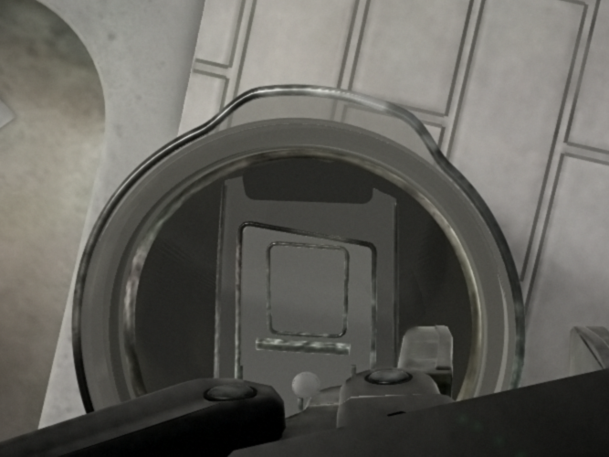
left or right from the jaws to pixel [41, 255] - left
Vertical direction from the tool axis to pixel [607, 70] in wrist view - up
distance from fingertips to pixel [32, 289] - 398mm
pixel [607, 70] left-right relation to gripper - right
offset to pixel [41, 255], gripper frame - 207mm to the left; 23mm down; 334mm forward
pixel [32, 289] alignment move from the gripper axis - 212mm to the left; 40mm down
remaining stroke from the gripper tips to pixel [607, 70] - 177mm
